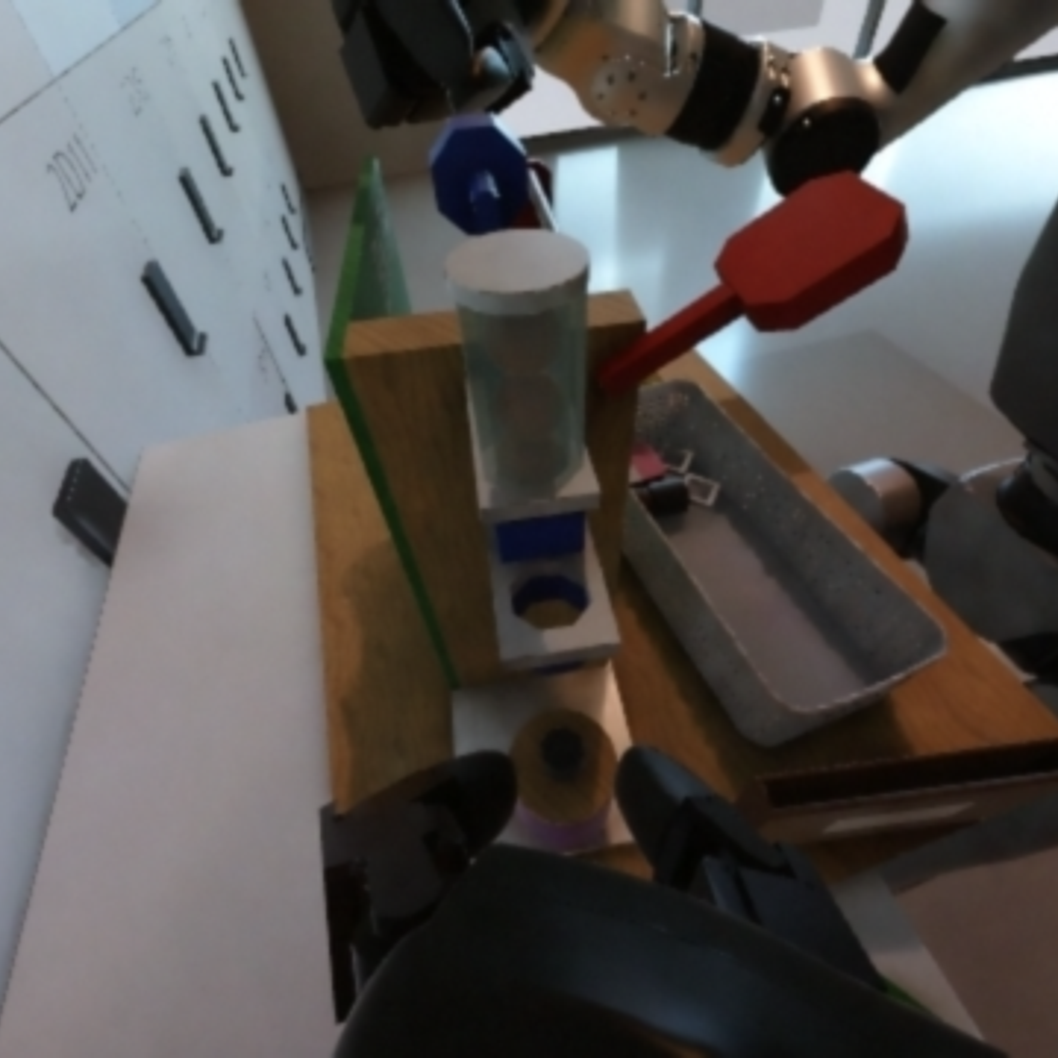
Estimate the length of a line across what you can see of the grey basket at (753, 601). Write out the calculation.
Actual size ≈ 11.4 cm
Edges: (677, 637), (812, 503)
Size in the image = √((812 - 677)² + (637 - 503)²) = 190 px
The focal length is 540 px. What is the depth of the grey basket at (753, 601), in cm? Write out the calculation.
Distance = focal length · actual size / size in the image = 540 · 11.4 / 190 = 32.4 cm
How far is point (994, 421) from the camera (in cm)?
158.5
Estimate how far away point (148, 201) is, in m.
0.710
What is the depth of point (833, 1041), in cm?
5.9
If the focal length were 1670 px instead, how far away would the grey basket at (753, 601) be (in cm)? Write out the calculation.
Distance = focal length · actual size / size in the image = 1670 · 11.4 / 190 = 100.2 cm
